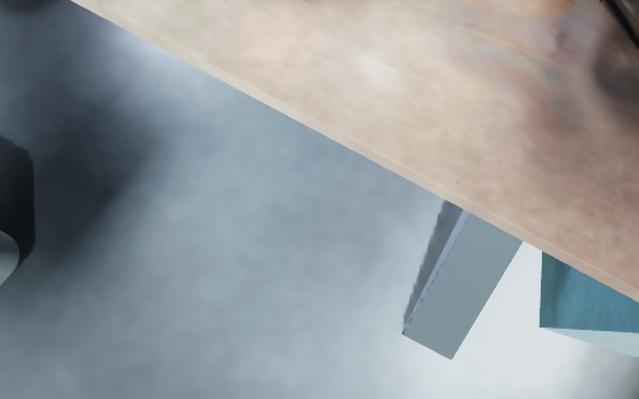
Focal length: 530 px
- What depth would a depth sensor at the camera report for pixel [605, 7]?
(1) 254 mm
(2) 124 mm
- 1
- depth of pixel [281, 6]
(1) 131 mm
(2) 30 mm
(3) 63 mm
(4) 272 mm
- 4
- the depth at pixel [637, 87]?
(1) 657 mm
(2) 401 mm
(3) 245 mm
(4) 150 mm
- 3
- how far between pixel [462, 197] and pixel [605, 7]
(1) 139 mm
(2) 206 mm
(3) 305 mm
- 1
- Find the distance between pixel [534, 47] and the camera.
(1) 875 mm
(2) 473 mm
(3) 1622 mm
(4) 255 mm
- 4
